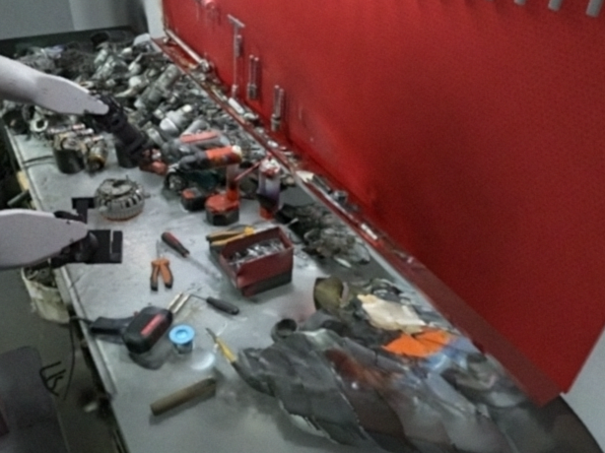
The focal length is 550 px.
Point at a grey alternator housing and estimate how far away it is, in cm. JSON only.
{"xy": [116, 193], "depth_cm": 147.0}
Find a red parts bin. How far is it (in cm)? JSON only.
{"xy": [283, 261], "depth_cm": 130.0}
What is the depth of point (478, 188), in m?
1.054
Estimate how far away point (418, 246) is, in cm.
126.7
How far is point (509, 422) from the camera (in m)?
1.018
